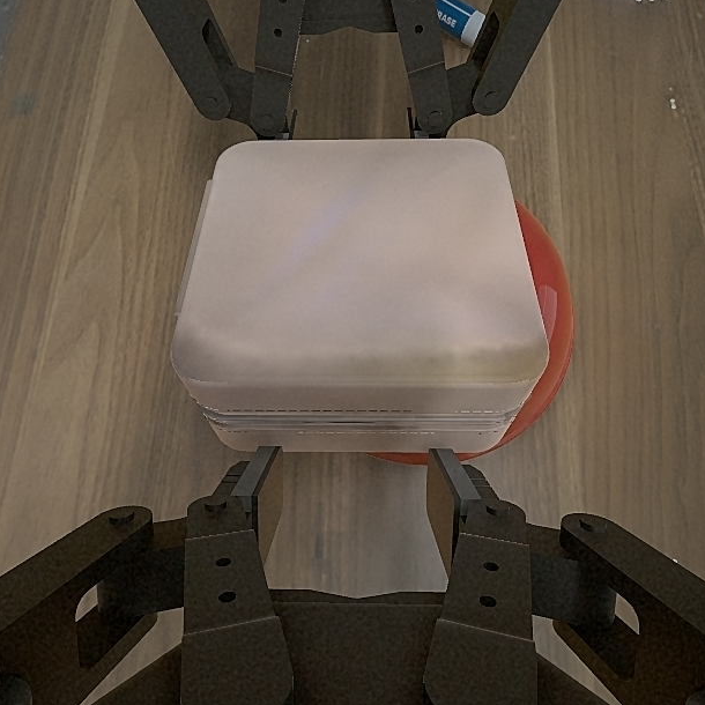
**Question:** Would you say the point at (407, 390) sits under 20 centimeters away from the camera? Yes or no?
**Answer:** yes

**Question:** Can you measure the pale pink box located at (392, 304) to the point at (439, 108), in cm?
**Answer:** Looks like 8.2 centimeters.

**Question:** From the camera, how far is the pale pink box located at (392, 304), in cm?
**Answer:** Depth: 13.0 centimeters.

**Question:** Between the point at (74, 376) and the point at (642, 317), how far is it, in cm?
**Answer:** About 30.6 centimeters, straight-line.

